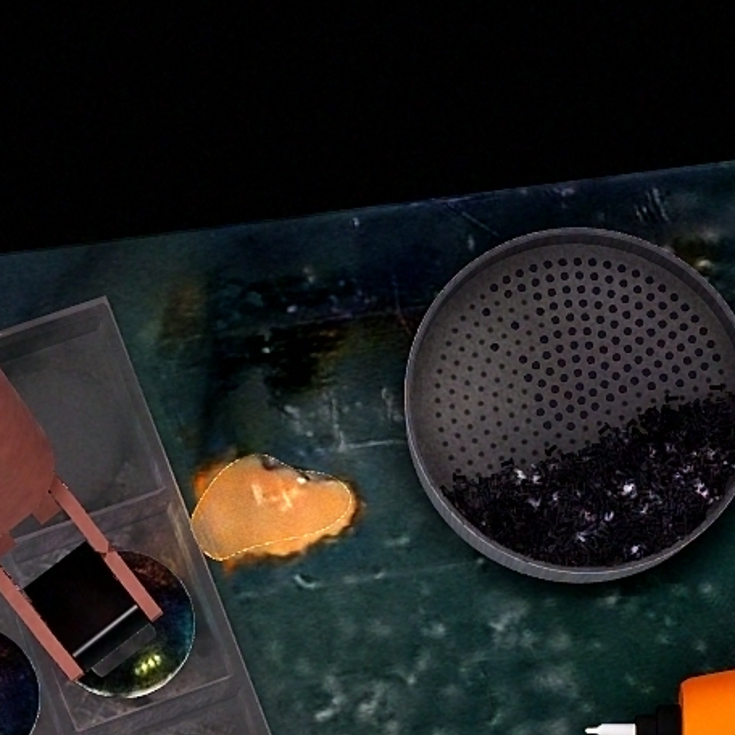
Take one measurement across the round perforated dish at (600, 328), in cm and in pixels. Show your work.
Actual span ≈ 11.4 cm
Opposite edges: (582, 227), (582, 583)
Span in the image = 583 − 227 = 356 px
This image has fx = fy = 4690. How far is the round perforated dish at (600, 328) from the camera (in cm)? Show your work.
Distance from the camera = focal length × actual span ÷ span in the image = 4690 × 11.4 ÷ 356 = 150.2 cm
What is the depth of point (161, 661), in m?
1.428
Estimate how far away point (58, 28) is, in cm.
168.9
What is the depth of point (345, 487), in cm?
145.7
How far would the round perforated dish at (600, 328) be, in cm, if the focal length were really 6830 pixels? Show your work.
Distance from the camera = focal length × actual span ÷ span in the image = 6830 × 11.4 ÷ 356 = 218.7 cm
